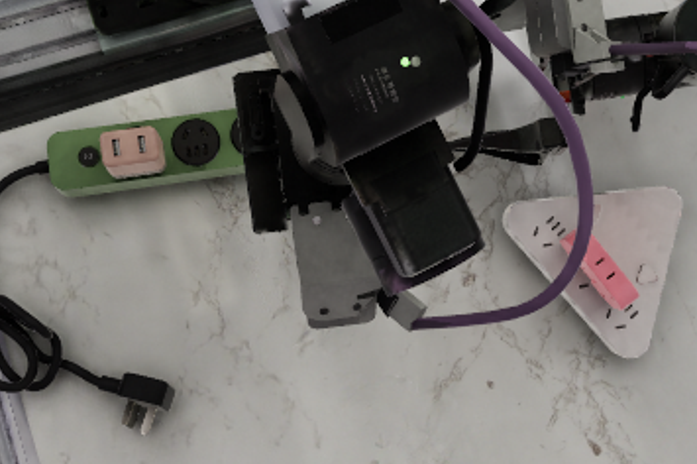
The pink dual usb charger seen at column 140, row 160 lies at a distance from the pink block seen at column 603, row 278 of about 340mm.
The z-distance from the camera to the pink dual usb charger is 690mm.
The pink dual usb charger is roughly 44mm across.
